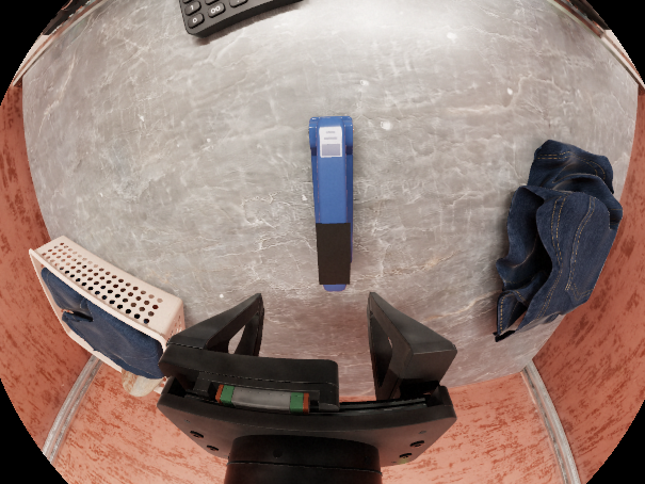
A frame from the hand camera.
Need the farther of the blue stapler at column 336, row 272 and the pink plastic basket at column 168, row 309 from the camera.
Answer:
the pink plastic basket
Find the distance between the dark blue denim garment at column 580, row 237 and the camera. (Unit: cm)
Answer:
15.8 centimetres
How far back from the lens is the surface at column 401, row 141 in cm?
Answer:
20.2 centimetres
